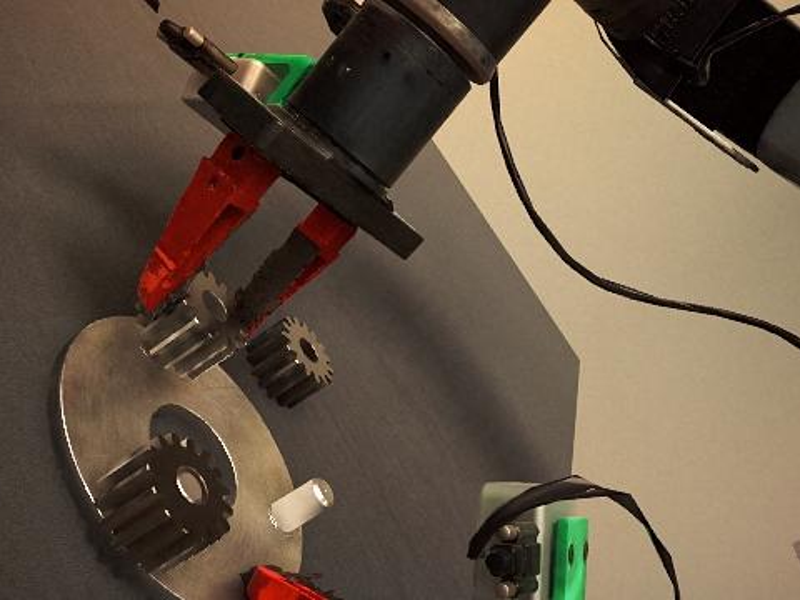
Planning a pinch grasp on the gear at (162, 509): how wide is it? 4.5 centimeters
